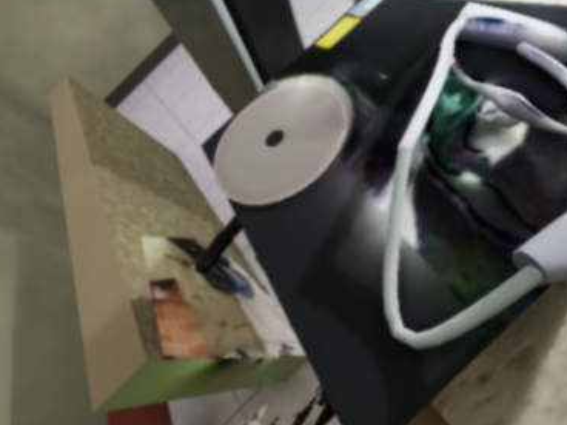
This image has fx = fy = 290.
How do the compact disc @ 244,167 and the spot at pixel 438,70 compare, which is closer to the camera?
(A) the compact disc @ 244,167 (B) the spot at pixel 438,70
B
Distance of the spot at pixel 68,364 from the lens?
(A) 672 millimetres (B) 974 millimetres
B
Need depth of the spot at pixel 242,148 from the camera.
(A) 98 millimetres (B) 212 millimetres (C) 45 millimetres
B
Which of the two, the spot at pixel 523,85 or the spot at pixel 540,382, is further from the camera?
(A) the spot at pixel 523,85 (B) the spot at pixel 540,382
B
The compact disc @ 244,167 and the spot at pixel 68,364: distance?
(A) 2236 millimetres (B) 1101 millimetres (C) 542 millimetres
B
